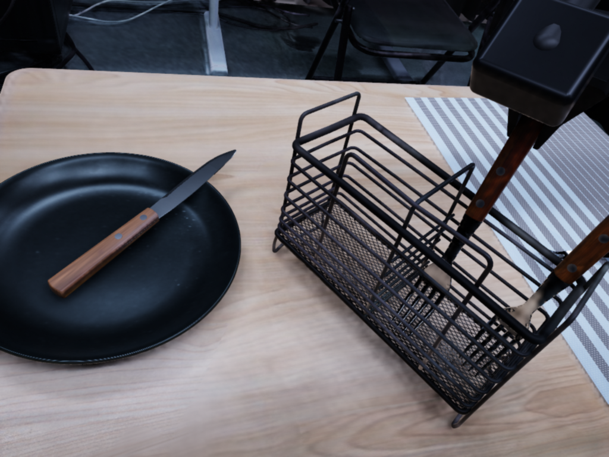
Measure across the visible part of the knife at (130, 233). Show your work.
True size ≈ 18.7 cm
Edge pixels: (53, 291), (228, 161)
Size in the image = √((228 - 53)² + (291 - 161)²) = 218 px
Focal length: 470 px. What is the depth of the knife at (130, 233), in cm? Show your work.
Depth = focal length × true size / size in the image = 470 × 18.7 / 218 = 40.3 cm
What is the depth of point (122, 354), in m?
0.31
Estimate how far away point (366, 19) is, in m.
1.23
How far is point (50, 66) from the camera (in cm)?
154.7
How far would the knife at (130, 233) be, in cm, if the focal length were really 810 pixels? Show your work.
Depth = focal length × true size / size in the image = 810 × 18.7 / 218 = 69.5 cm
